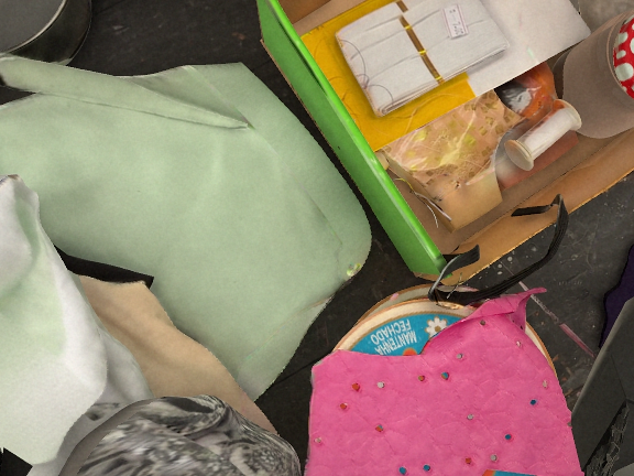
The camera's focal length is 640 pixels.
Operator: What's the distance from my viewpoint to point [148, 182] in centimetres?
Robot: Around 38.6 centimetres.
Operator: From this vantage point, how far off is point [477, 475] in centimetres?
Robot: Around 34.3 centimetres.
Operator: Report the depth value at point [201, 344]. (Unit: centimetres)
Robot: Around 38.7 centimetres.
